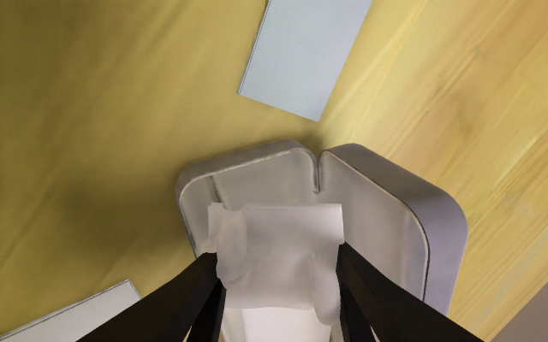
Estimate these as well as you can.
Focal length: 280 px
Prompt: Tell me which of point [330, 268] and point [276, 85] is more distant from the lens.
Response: Point [276, 85].

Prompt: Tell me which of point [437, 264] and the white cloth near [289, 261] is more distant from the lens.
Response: The white cloth near [289, 261].

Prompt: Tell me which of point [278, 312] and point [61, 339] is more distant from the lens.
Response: Point [278, 312].

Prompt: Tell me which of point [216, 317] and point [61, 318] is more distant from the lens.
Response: Point [61, 318].

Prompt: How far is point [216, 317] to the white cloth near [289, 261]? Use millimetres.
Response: 32 mm.

